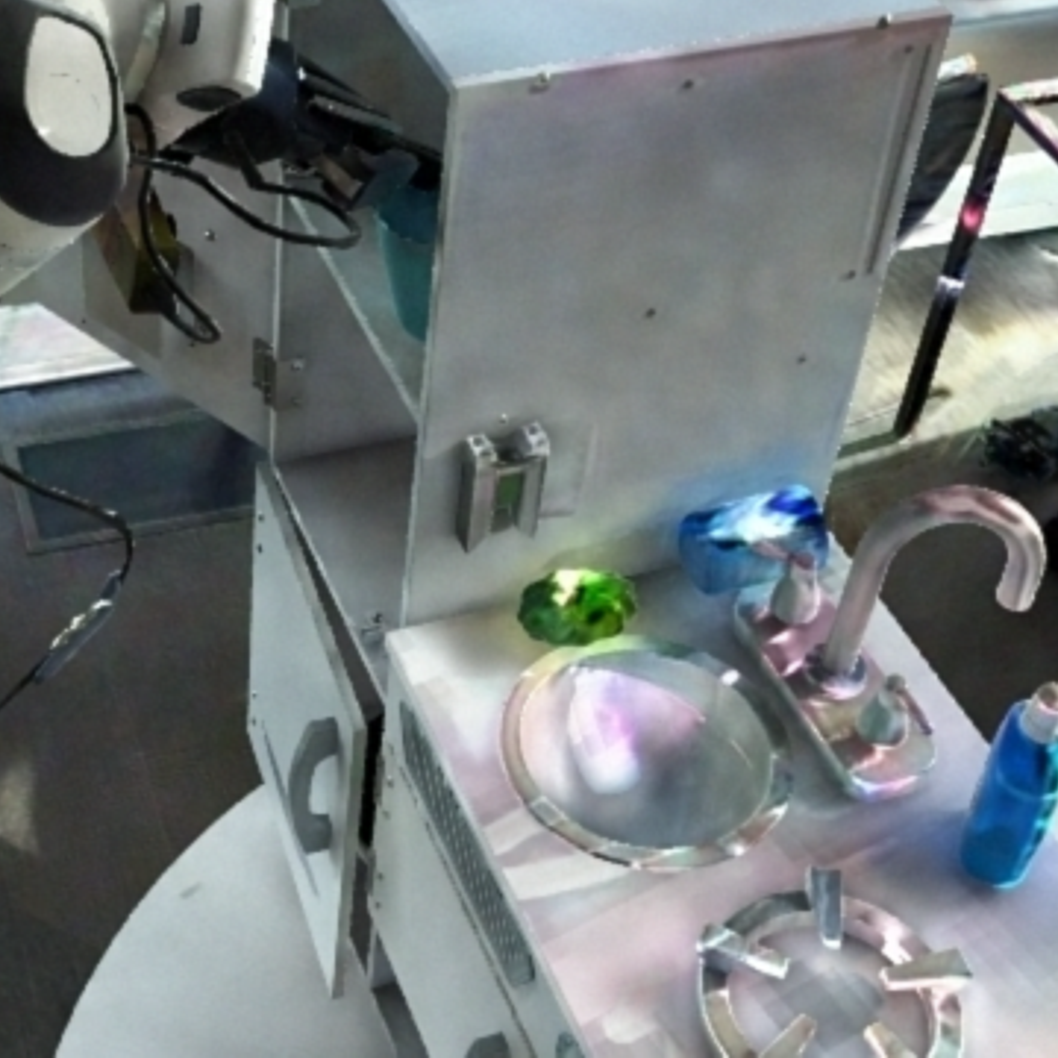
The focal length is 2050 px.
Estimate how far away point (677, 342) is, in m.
1.15
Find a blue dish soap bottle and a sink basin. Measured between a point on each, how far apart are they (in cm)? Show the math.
Blue dish soap bottle: pixel (1000, 850), depth ~ 106.8 cm
Sink basin: pixel (686, 797), depth ~ 120.4 cm
Offset across the image ~ 14.4 cm
Depth offset = 120.4 - 106.8 = 13.6 cm
Straight-line distance = sqrt(offset across the image**2 + depth offset**2) = sqrt(14.4**2 + 13.6**2) = 19.8 cm
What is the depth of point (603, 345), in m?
1.13
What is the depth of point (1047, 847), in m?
1.12
